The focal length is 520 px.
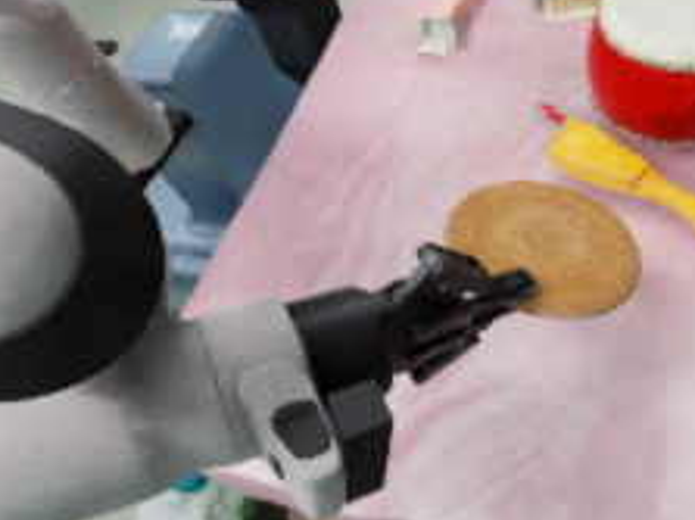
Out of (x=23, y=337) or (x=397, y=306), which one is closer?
(x=23, y=337)

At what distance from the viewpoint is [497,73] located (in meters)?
0.760

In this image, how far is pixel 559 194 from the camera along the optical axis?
0.432 m

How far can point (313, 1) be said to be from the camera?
3.655ft

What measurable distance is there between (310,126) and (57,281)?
0.671m

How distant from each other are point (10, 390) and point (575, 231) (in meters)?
0.370

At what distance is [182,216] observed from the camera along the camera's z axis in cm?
133.9

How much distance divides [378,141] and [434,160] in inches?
3.74

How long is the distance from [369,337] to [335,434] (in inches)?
2.28

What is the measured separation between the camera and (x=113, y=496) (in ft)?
0.853

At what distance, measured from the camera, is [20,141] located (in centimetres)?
18.5

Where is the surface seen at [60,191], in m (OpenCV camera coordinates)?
(-0.088, -0.020, 0.182)

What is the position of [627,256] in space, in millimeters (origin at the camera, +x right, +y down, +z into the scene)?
(223, -1, 378)

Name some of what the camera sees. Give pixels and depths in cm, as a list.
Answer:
- brown woven round coaster [506,216]: 41.3 cm

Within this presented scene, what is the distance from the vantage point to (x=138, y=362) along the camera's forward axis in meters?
0.274

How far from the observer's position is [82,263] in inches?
7.09

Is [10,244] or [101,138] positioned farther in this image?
[101,138]

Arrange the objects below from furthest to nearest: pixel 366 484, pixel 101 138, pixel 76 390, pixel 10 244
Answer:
1. pixel 101 138
2. pixel 366 484
3. pixel 76 390
4. pixel 10 244
